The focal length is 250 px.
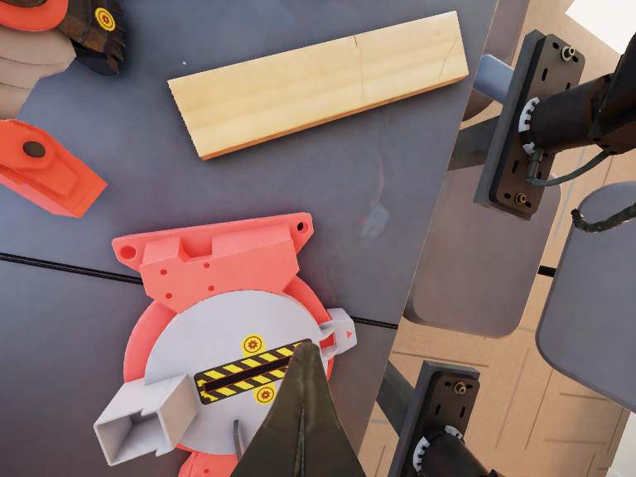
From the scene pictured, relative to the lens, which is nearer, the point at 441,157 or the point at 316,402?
the point at 316,402

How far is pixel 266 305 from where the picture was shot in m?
0.214

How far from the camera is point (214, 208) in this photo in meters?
0.235

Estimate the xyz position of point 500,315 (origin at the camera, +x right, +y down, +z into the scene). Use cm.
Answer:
(51.1, 21.7, 70.1)

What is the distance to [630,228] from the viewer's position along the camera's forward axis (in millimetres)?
565

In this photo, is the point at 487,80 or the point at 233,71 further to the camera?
the point at 487,80

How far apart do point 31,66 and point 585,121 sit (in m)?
0.438

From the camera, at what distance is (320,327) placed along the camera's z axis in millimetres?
239

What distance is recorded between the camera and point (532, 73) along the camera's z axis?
0.291 meters

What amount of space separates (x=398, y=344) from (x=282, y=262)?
113.2 cm

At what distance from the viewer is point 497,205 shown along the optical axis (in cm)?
30.9

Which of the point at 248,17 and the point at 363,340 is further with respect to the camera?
the point at 363,340

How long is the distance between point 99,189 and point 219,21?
0.566ft

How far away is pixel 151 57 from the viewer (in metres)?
0.209

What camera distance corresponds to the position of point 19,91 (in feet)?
0.491

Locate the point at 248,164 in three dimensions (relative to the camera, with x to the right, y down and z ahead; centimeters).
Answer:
(-6.6, -7.0, 23.8)

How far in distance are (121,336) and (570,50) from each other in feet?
1.847
